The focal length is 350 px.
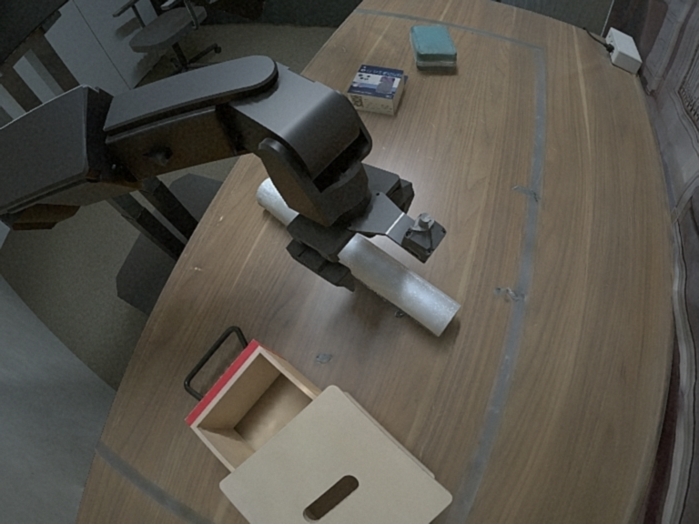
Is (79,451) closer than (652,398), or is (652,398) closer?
(652,398)

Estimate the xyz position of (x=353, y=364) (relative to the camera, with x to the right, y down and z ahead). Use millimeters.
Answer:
(5, 121, 403)

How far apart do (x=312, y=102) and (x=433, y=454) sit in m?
0.373

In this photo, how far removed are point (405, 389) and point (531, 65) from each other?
0.682 metres

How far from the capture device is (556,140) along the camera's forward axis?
50.8 cm

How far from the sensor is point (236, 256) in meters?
0.477

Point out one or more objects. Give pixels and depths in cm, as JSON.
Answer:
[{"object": "long whitish cylinder", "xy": [420, 297], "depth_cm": 38.1}, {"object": "small teal case", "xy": [440, 53], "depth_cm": 55.6}, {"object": "white power outlet box", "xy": [620, 55], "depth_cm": 55.8}, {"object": "red fronted wooden drawer", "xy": [250, 405], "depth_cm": 37.9}]

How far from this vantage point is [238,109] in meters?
0.234

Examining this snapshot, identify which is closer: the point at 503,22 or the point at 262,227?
the point at 262,227

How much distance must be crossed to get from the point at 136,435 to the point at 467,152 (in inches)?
25.29

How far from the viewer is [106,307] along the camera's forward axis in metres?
1.442

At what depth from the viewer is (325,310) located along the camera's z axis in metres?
0.433

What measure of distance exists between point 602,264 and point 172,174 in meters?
1.928

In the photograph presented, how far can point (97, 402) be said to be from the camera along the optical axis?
3.332 feet

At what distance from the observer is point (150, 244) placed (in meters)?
1.262

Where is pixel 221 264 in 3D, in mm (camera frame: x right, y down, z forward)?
(-180, 3, 475)

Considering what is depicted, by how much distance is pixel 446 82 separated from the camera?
0.582 meters

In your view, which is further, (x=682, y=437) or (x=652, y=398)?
(x=652, y=398)
